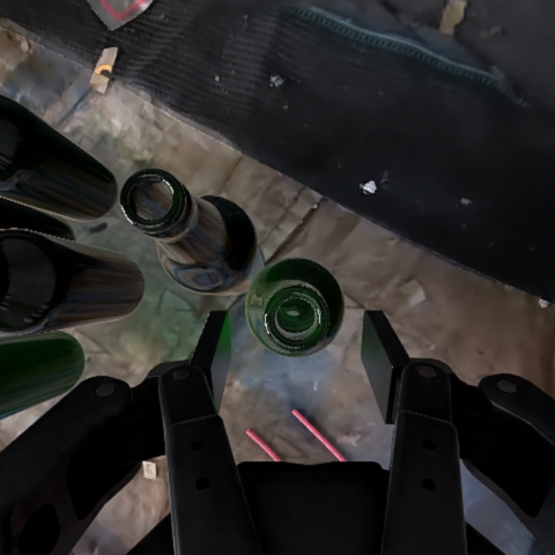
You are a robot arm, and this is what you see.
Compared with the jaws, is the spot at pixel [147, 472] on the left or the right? Left.
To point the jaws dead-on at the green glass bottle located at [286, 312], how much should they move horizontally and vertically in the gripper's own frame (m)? 0.001 m left, 0.108 m down.
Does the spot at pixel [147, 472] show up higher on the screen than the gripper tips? No.
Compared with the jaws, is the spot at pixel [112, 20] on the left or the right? Left.
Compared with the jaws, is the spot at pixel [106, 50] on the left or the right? Left.
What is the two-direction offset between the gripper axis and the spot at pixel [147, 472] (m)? 0.147 m left, 0.263 m down.
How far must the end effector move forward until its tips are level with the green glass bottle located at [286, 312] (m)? 0.220 m.
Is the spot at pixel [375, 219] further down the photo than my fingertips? No.
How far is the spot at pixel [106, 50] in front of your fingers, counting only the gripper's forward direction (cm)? 34.3 cm.
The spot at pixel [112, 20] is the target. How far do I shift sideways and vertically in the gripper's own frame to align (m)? 0.191 m left, 0.183 m up.
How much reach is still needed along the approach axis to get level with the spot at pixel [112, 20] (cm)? 35.4 cm.
